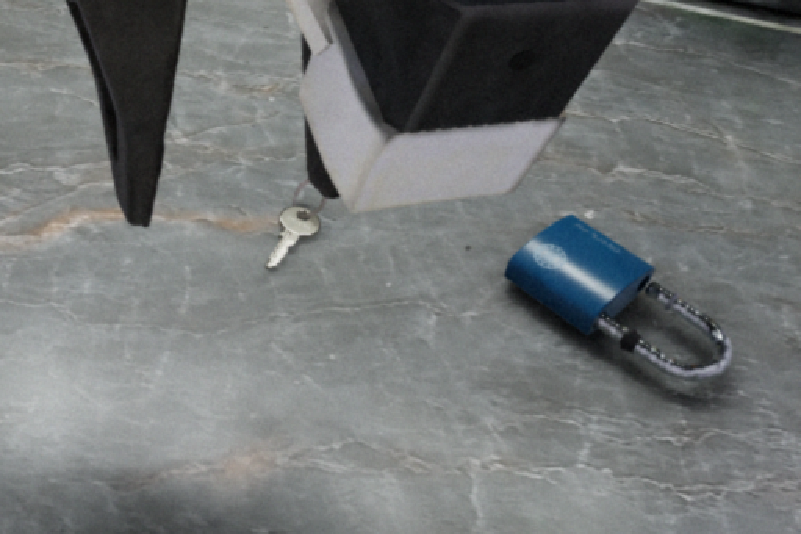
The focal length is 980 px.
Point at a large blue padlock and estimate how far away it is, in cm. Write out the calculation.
Pixel: (598, 265)
Edge pixels: (530, 241), (724, 370)
Span in pixels = √((724 − 530)² + (370 − 241)²) = 233 px
True span ≈ 7.2 cm
Depth = focal length × true span ÷ span in pixels = 980 × 7.2 ÷ 233 = 30.3 cm
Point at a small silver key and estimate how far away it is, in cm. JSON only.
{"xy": [290, 221], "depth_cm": 34.1}
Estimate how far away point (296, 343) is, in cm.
30.4
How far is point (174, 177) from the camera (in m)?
0.36
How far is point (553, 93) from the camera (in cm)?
13.9
